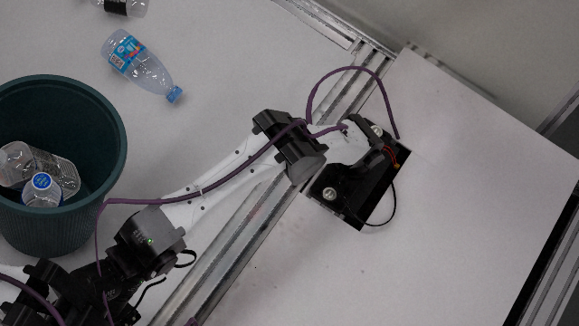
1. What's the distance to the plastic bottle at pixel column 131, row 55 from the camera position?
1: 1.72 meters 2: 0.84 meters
1
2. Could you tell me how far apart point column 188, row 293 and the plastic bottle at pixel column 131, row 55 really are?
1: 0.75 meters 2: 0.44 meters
2
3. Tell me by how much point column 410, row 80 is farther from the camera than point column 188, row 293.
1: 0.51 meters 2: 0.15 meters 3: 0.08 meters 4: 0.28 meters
4
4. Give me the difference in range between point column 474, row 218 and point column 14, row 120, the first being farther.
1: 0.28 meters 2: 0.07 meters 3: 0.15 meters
1
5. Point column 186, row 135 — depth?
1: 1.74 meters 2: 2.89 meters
1
